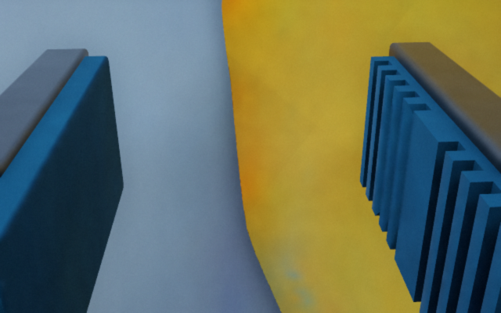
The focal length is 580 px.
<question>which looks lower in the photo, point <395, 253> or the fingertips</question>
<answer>In the photo, point <395, 253> appears lower than the fingertips.</answer>
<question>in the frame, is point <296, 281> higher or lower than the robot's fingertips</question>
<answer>In the frame, point <296, 281> appears lower than the robot's fingertips.</answer>
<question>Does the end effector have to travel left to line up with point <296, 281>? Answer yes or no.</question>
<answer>no</answer>
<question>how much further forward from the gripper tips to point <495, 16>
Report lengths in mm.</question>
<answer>Roughly 40 mm ahead of the tips.</answer>
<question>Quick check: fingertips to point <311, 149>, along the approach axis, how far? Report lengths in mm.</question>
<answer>That'd be 29 mm.</answer>
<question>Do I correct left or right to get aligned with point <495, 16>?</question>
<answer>right</answer>
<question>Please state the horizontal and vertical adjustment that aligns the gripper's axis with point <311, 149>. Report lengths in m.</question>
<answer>It's 0.016 m right and 0.019 m down.</answer>
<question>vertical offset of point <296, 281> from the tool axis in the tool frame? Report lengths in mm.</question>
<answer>Shift 44 mm down.</answer>
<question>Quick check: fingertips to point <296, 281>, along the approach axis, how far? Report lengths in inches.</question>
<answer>Roughly 0.6 in ahead of the tips.</answer>
